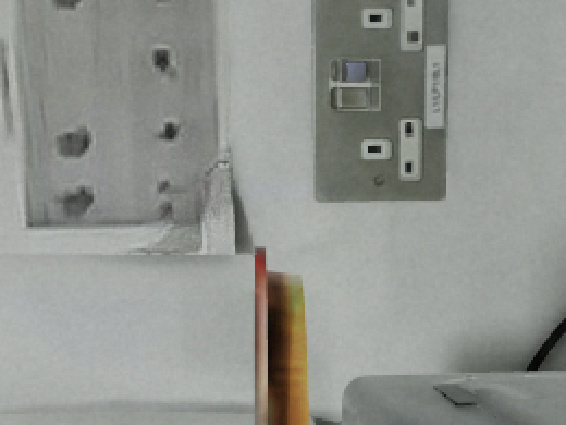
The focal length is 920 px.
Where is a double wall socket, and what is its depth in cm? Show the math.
Position in the image: (382, 18)
Opposite edges: (313, 82), (447, 82)
Apparent size = 447 − 313 = 134 px
Actual size ≈ 8.6 cm
Depth = focal length × actual size ÷ apparent size = 920 × 8.6 ÷ 134 = 59.0 cm
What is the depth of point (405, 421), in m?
0.356
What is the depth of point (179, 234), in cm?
57.5
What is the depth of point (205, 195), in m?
0.579
